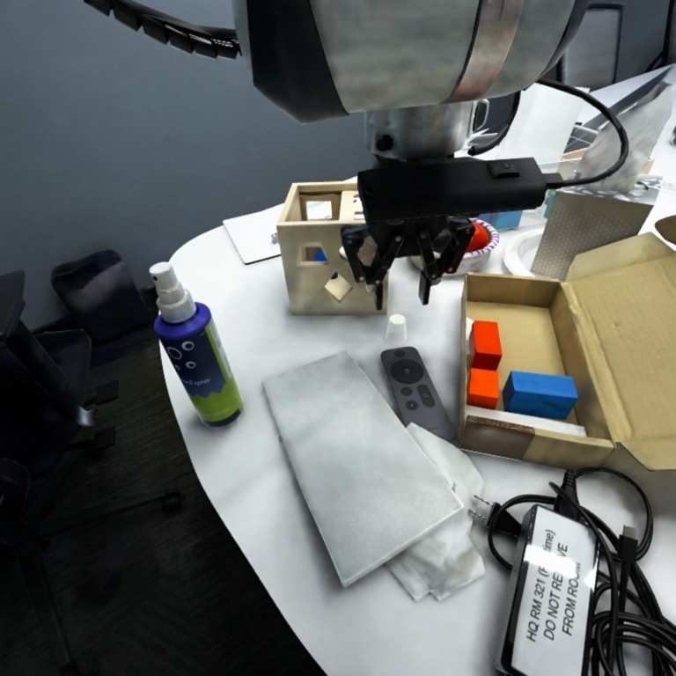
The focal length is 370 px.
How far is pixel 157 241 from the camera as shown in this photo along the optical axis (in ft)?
5.959

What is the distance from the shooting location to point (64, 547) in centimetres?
106.5

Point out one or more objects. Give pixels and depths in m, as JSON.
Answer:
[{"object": "white slab", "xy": [351, 468], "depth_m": 0.345}, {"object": "chair", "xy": [32, 422], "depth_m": 0.731}, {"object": "white bottle cap", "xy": [394, 336], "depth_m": 0.479}, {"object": "dark grey remote", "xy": [431, 415], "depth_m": 0.393}, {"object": "plain blue block", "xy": [535, 398], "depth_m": 0.377}, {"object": "black power adapter", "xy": [547, 629], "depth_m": 0.236}]

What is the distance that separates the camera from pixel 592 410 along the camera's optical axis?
1.177ft

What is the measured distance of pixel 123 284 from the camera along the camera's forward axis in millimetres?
1613

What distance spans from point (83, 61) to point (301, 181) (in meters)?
1.072

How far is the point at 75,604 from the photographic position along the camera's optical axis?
958 mm

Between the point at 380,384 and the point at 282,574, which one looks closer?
the point at 282,574

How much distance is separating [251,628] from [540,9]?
1.166 metres

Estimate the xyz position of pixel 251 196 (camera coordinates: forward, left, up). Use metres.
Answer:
(1.995, 0.468, 0.763)

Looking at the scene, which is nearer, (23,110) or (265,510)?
(265,510)

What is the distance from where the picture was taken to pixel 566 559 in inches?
10.13

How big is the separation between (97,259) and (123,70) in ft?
2.412

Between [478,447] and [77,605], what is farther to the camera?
[77,605]

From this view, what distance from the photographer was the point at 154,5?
4.532 ft

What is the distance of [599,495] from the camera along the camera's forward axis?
12.95 inches

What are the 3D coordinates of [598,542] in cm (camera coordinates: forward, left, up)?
(26.1, -18.4, -14.4)

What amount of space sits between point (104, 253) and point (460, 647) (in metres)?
1.830
